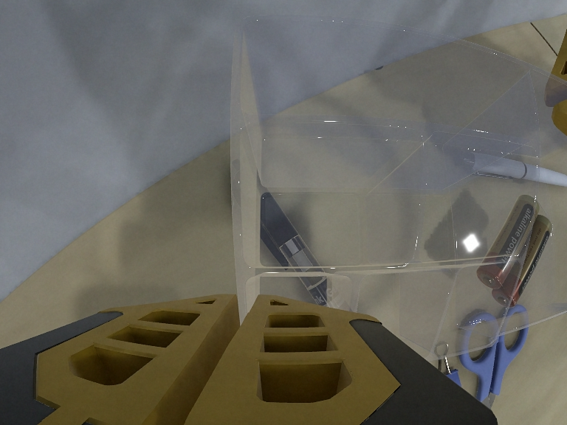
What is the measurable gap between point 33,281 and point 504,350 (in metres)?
0.316

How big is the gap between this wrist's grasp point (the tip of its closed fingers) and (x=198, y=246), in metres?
0.073

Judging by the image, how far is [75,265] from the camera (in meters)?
0.137

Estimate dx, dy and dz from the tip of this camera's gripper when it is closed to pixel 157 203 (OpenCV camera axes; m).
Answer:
(-0.060, -0.033, 0.067)

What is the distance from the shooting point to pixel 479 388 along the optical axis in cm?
12.3

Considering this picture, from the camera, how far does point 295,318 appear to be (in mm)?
55

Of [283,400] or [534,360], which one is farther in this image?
[534,360]

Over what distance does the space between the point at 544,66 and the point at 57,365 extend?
0.395 m

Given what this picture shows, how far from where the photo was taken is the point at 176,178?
148 mm

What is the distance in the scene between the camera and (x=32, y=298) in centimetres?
13.1

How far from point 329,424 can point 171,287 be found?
0.447ft

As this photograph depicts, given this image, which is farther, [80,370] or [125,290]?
[125,290]

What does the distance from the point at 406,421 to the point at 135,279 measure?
0.152m

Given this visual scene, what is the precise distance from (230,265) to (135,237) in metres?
0.057

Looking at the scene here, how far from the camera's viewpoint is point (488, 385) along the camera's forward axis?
121 millimetres

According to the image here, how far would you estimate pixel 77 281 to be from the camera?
13.5cm

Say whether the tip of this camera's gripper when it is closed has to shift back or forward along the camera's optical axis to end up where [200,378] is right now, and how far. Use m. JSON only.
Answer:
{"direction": "back", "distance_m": 0.043}

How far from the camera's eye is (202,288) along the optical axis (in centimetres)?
13.7

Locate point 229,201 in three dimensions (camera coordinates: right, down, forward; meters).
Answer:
(-0.028, -0.006, 0.146)

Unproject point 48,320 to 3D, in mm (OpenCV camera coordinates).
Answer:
(-156, 72, 129)

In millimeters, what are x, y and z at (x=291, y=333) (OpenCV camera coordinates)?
(1, 20, 43)

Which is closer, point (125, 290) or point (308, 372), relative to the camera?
point (308, 372)

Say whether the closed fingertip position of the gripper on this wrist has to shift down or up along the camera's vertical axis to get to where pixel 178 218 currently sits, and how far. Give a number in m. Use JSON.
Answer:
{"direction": "up", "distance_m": 0.025}

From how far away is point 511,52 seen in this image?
179 mm

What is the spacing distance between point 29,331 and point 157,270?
0.124m
